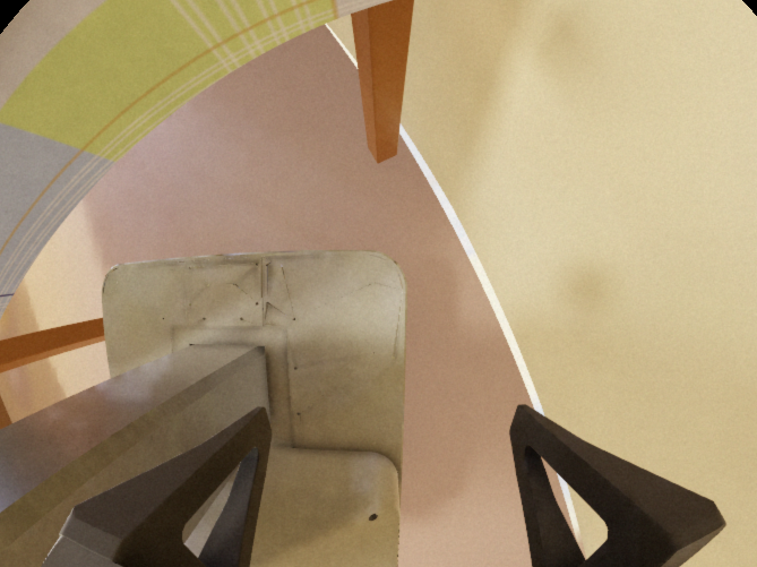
- side shift to align with the spot at <96, 440>: left by 7.0 inches
- the spot at <165, 427> lateral offset from the gripper axis: left by 6.4 inches
- the spot at <258, 394> forward separation from fingertips along the gripper's pointing direction: 9.0 inches
- TCP lateral offset to the spot at <258, 394>: left by 6.5 inches
- the spot at <96, 440> ahead of fingertips along the gripper's pointing direction: 0.3 inches
